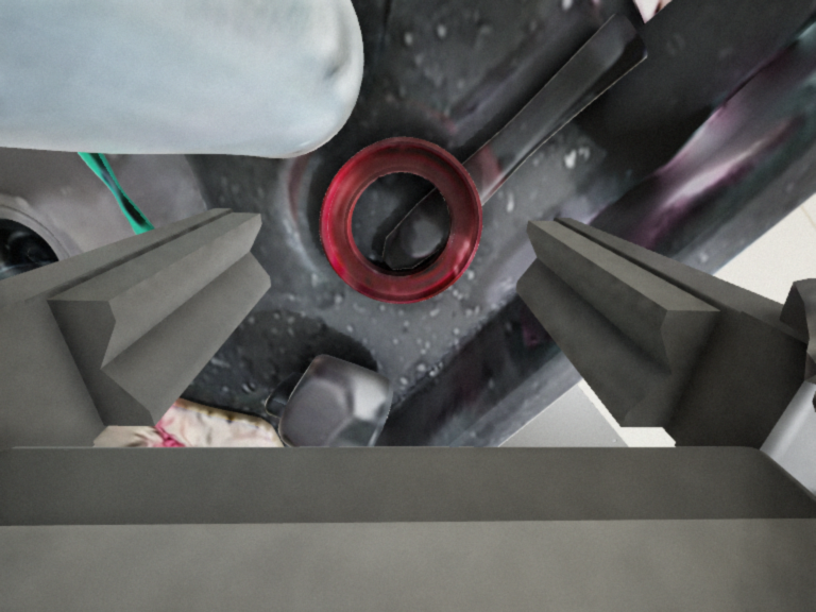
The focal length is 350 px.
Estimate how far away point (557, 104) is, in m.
0.11
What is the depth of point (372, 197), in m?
0.13
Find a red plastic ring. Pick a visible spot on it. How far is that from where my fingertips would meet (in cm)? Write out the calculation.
Where the fingertips would meet: pixel (395, 243), depth ~ 11.0 cm
Red plastic ring: pixel (445, 169), depth ~ 11.5 cm
Ahead = object depth - fingertip depth = 11.5 - 11.0 = 0.5 cm
Right of the fingertips ~ 1.6 cm
Down from the fingertips ~ -2.5 cm
Distance = sqrt(ahead**2 + right**2 + down**2) = sqrt(0.5**2 + 1.6**2 + (-2.5)**2) = 3.0 cm
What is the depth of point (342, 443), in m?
0.12
